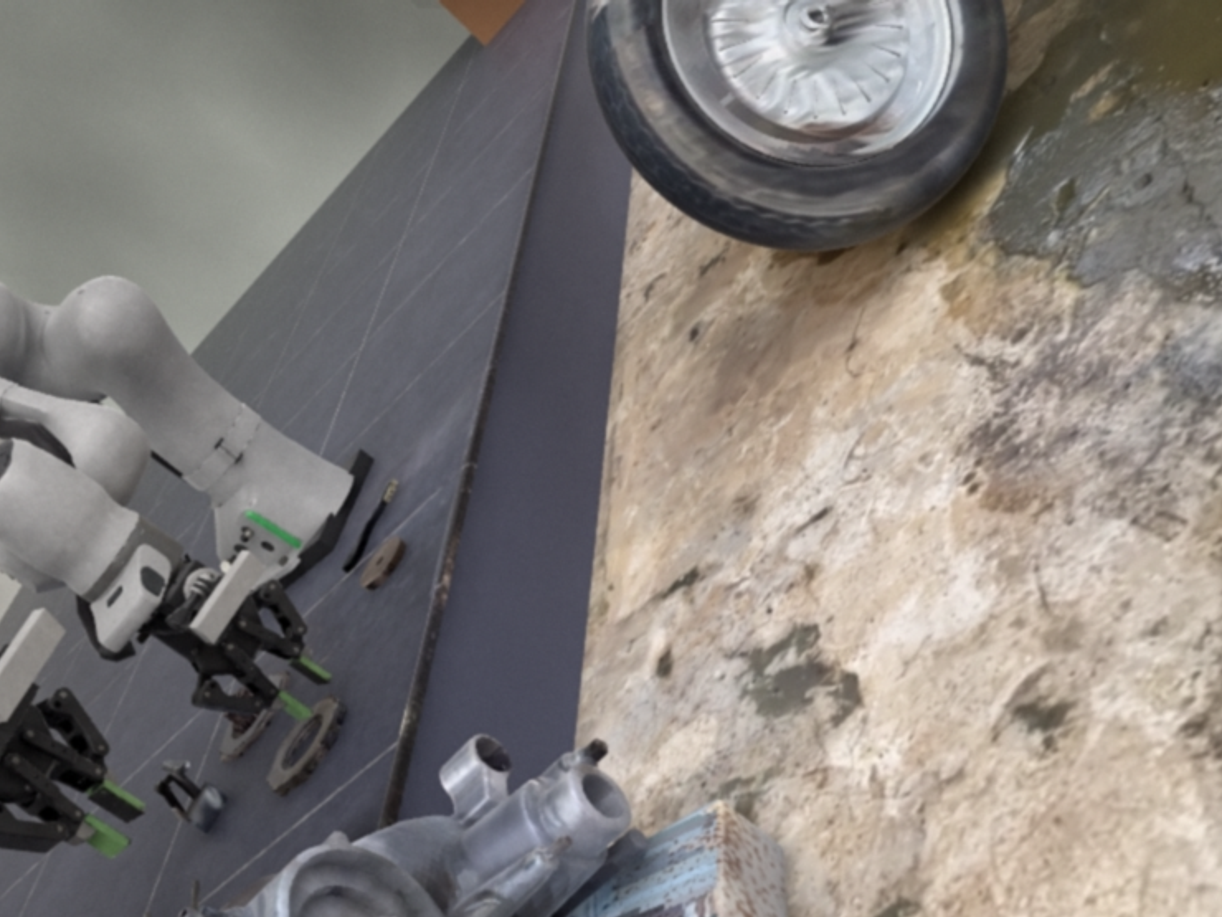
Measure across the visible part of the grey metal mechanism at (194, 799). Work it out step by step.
True span ≈ 6.4 cm
Opposite edges: (166, 775), (216, 818)
Span in pixels = √((216 - 166)² + (818 - 775)²) = 66 px
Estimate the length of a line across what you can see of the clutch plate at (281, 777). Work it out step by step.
True span ≈ 10.0 cm
Opposite edges: (270, 784), (337, 700)
Span in pixels = √((337 - 270)² + (784 - 700)²) = 107 px
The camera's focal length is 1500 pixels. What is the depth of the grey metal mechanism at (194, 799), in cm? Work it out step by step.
Distance from the camera = focal length × true span / span in pixels = 1500 × 6.4 / 66 = 145.5 cm
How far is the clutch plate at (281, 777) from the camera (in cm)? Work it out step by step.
Distance from the camera = focal length × true span / span in pixels = 1500 × 10.0 / 107 = 140.2 cm
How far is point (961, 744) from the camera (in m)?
0.95
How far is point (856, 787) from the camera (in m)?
1.01
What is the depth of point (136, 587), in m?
1.25
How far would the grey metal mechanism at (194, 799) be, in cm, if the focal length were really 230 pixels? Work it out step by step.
Distance from the camera = focal length × true span / span in pixels = 230 × 6.4 / 66 = 22.3 cm
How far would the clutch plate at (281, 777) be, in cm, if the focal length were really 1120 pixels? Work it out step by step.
Distance from the camera = focal length × true span / span in pixels = 1120 × 10.0 / 107 = 104.7 cm
